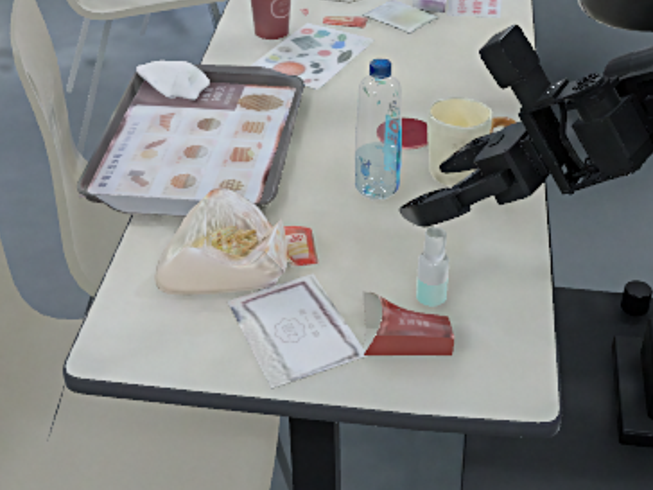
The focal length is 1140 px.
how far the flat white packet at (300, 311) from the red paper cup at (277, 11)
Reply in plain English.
Around 0.78 meters.
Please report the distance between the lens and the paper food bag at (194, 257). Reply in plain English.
I'd estimate 1.47 meters.
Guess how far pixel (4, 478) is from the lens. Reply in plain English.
About 1.66 meters.
